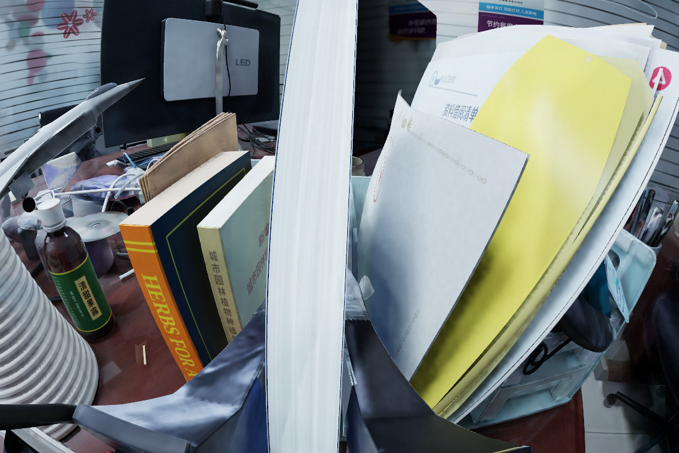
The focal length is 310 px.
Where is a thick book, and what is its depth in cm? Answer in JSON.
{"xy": [312, 415], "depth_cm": 5.8}
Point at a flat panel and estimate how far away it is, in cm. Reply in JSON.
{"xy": [228, 44], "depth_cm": 85.4}
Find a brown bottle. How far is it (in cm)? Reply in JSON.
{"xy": [79, 290], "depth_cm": 23.7}
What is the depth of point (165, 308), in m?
0.13
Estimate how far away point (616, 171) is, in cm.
8.1
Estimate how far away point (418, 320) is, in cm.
12.2
